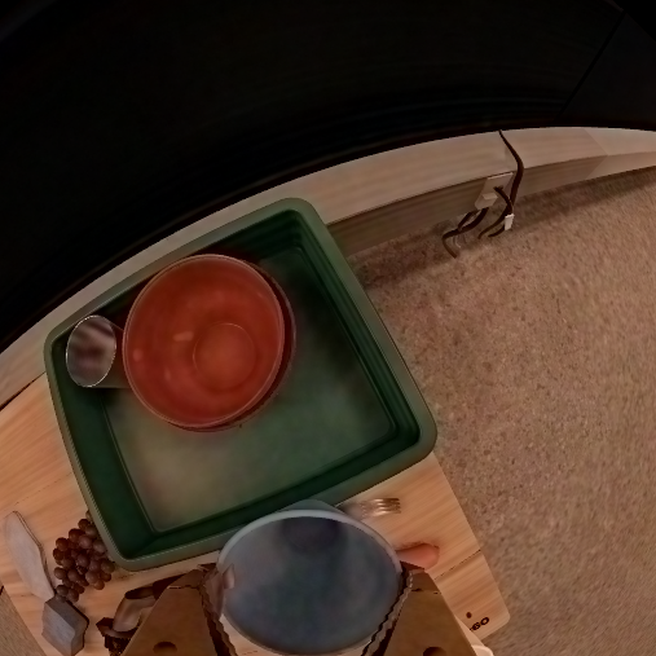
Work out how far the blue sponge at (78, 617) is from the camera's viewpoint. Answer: It's 20.6 cm away.
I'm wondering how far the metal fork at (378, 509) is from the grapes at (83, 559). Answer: Close to 36.2 cm.
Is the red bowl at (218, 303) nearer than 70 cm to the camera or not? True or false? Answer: true
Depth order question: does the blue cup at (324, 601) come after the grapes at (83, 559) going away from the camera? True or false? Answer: false
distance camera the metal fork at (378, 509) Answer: 28.0 cm, roughly.
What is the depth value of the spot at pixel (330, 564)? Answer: Roughly 16.1 cm from the viewpoint.
